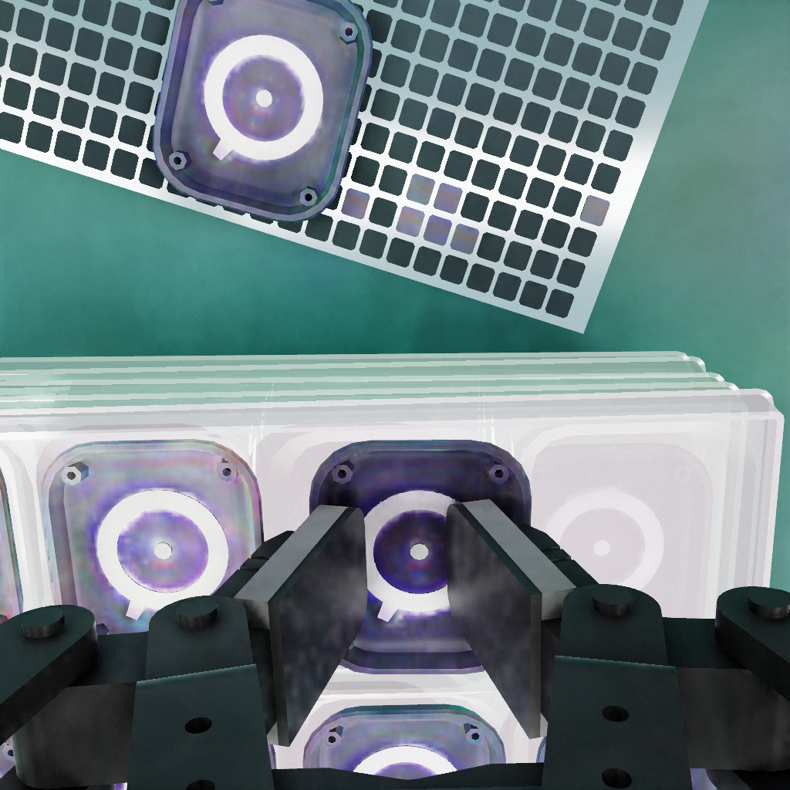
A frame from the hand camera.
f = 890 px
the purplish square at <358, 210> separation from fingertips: 7 centimetres.
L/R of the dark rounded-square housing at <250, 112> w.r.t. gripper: Left.
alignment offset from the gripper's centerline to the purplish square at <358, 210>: Left 1 centimetre / up 6 centimetres.
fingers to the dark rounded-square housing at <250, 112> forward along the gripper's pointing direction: 4 centimetres.
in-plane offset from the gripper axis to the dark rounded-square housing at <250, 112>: Left 3 centimetres / up 8 centimetres.
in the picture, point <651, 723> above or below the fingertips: Below.
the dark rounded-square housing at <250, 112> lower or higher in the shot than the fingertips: Higher.
